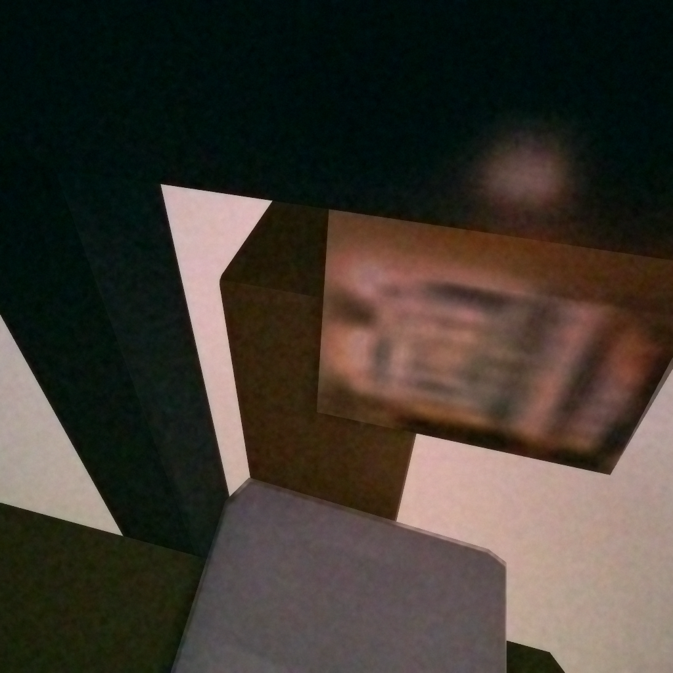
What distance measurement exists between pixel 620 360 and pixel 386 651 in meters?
0.134

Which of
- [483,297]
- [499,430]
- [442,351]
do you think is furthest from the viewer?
[499,430]

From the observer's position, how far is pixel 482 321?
7.09 inches

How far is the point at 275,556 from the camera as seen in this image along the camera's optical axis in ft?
0.707

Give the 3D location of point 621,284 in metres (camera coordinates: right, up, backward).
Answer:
(0.087, 0.016, -0.158)

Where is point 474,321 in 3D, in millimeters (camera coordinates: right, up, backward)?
(48, 5, -181)

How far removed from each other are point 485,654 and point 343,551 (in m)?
0.065

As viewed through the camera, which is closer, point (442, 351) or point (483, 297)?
point (483, 297)

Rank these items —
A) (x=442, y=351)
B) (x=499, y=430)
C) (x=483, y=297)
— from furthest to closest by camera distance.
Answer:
1. (x=499, y=430)
2. (x=442, y=351)
3. (x=483, y=297)

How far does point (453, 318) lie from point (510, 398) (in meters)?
0.045

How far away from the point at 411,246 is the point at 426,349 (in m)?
0.045

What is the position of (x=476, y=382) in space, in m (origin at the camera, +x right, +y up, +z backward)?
(0.054, -0.018, -0.200)

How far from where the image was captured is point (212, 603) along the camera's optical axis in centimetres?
20.4

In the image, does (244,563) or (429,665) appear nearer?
(429,665)

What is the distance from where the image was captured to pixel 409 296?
0.180 metres

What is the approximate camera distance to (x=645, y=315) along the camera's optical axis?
163mm

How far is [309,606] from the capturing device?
0.201m

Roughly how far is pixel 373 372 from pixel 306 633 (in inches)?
3.98

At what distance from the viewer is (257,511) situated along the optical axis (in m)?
0.232

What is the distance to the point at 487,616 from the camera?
202 millimetres

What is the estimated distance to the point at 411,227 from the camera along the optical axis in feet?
0.532

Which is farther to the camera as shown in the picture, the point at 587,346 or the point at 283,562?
the point at 283,562

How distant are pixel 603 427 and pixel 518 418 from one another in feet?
0.101
